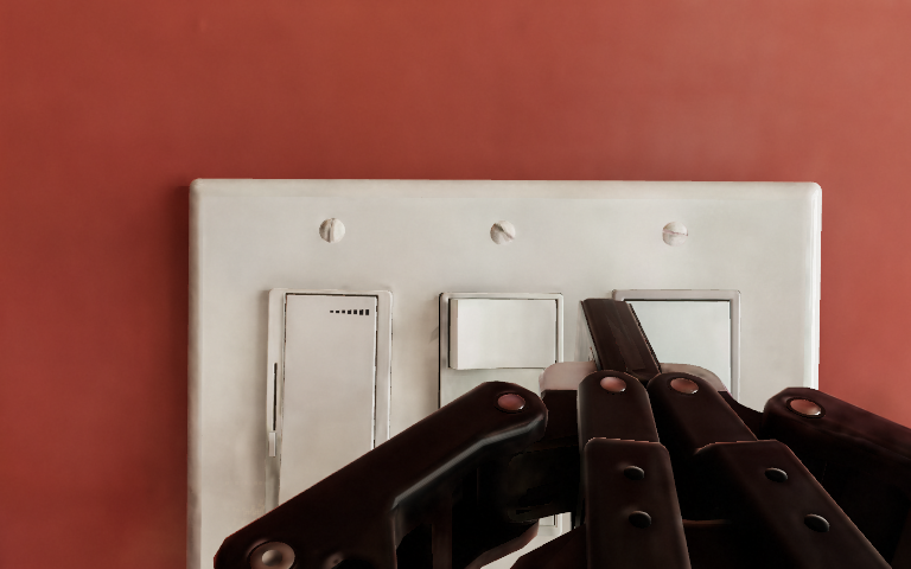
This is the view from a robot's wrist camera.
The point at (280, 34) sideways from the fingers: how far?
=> Left by 3.3 in
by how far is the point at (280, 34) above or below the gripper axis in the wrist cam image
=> Up by 2.5 in
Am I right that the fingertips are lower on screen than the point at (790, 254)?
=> Yes
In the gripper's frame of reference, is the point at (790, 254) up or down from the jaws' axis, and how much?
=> Up by 0.4 in
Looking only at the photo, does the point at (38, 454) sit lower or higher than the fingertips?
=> Lower
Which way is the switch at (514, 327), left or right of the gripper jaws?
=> Left
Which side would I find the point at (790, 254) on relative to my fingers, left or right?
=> Right
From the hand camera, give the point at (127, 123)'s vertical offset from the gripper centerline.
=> Up by 1.6 in
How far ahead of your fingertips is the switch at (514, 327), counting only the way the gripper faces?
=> 0.7 in
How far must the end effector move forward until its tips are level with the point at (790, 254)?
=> 1.1 in
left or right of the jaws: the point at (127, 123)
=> Left
